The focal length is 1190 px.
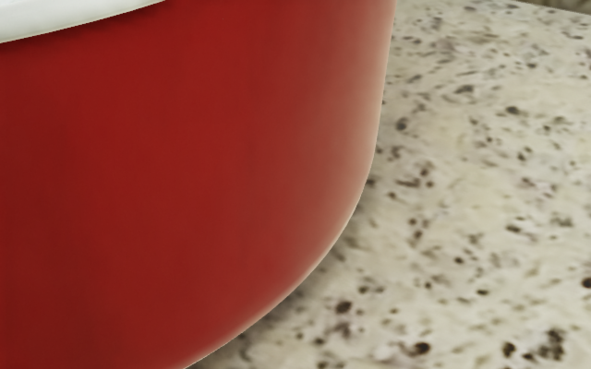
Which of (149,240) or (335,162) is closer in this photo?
(149,240)

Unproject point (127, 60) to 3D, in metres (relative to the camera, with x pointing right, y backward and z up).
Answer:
(-0.034, -0.240, 0.025)

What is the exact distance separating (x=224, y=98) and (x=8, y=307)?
0.226ft

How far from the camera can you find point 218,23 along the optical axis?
24.9 centimetres

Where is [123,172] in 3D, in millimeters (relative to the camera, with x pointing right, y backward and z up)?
(-38, -259, 3)

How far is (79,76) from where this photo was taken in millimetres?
236

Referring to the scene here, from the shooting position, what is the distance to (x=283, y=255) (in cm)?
32.3

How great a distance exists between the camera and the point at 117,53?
0.24 m

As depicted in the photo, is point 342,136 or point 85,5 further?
point 342,136

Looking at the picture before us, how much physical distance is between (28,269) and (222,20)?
2.80 inches

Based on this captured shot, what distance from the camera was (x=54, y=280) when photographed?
270 mm

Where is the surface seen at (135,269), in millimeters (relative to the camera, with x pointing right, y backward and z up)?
(-38, -281, -20)

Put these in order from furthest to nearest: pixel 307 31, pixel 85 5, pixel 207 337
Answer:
pixel 207 337
pixel 307 31
pixel 85 5

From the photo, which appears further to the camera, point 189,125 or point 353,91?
point 353,91

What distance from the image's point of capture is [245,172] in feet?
0.94

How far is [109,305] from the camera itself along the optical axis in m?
0.28

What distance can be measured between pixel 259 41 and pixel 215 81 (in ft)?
0.04

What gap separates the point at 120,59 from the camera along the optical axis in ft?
0.78

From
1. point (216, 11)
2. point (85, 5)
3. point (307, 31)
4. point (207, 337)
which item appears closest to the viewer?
point (85, 5)

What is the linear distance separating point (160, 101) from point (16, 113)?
3.2 cm

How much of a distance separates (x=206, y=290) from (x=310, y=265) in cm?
4.8

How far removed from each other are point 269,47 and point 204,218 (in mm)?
46

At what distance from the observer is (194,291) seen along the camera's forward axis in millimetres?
299
